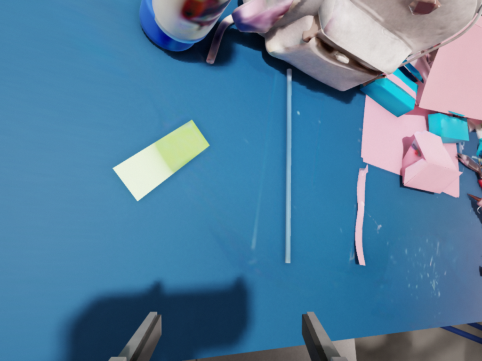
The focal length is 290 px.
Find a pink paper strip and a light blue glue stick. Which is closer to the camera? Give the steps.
Pink paper strip: pixel (359, 255), depth ~ 44.9 cm
Light blue glue stick: pixel (287, 222), depth ~ 39.4 cm
Depths: 39.4 < 44.9
Closer: light blue glue stick
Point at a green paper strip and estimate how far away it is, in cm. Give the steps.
Pixel: (154, 168)
Edges: (125, 184), (198, 129)
Apparent size = sqrt((198 - 125)**2 + (184 - 129)**2) = 91 px
Physical size ~ 10.6 cm
Depth = focal length * physical size / apparent size = 290 * 10.6 / 91 = 33.8 cm
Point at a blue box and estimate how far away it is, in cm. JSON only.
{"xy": [455, 131], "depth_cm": 59.3}
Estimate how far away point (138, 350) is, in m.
0.137
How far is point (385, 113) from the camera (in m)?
0.531
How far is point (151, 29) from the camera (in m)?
0.318
